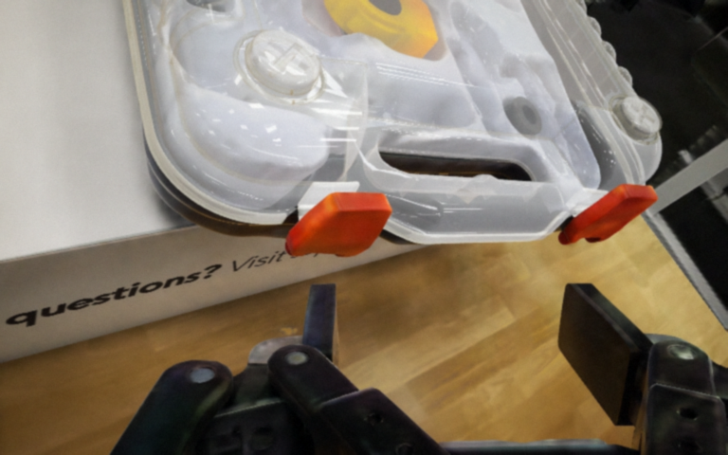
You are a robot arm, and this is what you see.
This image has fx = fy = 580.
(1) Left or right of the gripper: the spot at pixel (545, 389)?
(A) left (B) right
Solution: B
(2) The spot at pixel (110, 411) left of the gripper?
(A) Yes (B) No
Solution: A
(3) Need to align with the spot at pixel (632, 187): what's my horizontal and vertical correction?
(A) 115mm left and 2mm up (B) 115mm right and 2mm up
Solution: B
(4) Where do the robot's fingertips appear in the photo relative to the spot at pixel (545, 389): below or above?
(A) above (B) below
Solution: A
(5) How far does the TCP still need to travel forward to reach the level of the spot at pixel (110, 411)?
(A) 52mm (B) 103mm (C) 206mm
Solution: B
